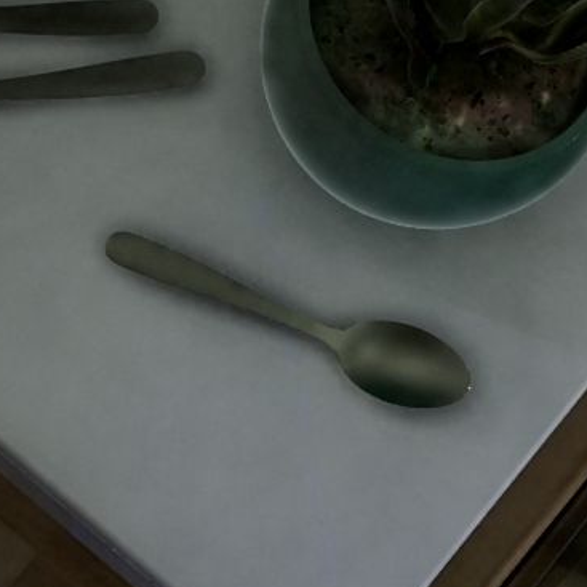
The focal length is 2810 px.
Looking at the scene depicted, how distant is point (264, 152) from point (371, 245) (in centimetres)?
5.9

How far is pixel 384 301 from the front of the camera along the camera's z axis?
45.79 inches

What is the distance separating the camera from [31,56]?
3.825 ft

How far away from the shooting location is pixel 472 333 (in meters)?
1.167

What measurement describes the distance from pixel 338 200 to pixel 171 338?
9.5 centimetres

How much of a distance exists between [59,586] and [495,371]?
198mm

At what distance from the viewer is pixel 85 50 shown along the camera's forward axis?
117.2 cm

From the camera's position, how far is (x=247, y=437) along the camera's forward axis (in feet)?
3.714

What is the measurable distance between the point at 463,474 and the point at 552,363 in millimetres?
64

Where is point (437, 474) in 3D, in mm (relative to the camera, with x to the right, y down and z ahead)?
(59, 74, 1144)

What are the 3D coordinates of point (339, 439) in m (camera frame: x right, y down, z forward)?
(0.019, 0.059, 1.140)

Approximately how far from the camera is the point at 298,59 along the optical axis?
1080 millimetres

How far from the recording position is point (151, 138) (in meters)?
1.165

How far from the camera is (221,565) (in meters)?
1.113
